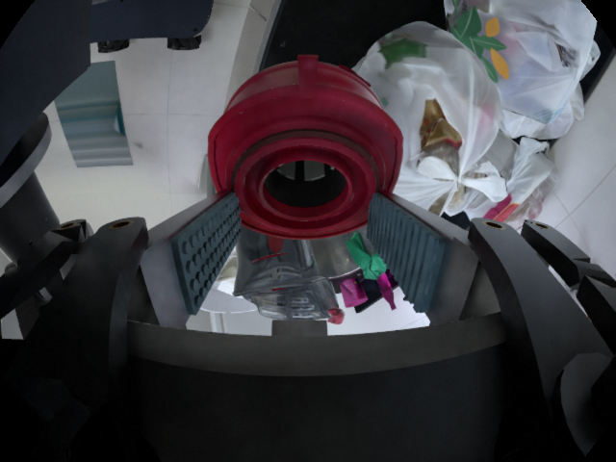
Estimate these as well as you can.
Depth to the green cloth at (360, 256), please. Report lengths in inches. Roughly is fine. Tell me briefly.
Looks like 33 inches.
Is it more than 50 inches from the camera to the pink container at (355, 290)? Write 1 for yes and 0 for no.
0
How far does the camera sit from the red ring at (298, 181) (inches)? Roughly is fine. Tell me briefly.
5 inches from the camera.
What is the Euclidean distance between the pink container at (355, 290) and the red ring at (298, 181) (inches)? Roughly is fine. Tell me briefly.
Around 33 inches, point to point.
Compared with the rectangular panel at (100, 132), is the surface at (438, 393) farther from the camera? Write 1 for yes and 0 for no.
0
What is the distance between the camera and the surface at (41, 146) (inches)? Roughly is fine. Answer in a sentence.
The camera is 5 inches from the surface at (41, 146).
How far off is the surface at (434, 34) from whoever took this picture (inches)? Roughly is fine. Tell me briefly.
Around 7 inches.
